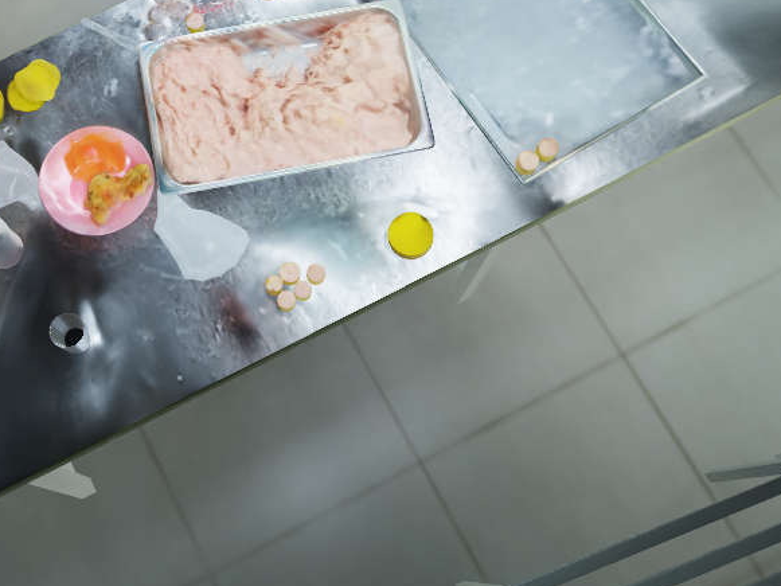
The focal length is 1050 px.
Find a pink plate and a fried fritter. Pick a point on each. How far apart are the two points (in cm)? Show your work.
Pink plate: at (116, 153), depth ≈ 206.8 cm
Fried fritter: at (114, 187), depth ≈ 202.9 cm
Offset in the image plane ≈ 6.8 cm
Depth offset = 206.8 − 202.9 = 3.9 cm
Straight-line distance = √(offset in the image plane² + depth offset²) = √(6.8² + 3.9²) = 7.8 cm
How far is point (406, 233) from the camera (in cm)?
197.9
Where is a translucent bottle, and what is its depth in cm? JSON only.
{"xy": [0, 256], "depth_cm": 195.4}
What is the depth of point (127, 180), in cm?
203.5
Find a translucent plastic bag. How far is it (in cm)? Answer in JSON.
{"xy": [12, 172], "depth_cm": 201.3}
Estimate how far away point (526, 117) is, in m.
2.059
